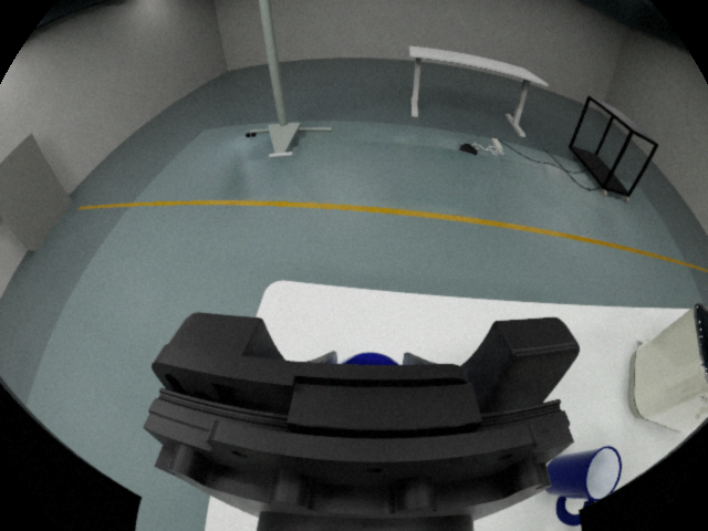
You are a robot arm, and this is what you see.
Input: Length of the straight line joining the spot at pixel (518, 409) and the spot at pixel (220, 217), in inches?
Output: Best guess: 78.6 inches.
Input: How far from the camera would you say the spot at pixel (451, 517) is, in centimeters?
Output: It's about 3.7 centimeters away.
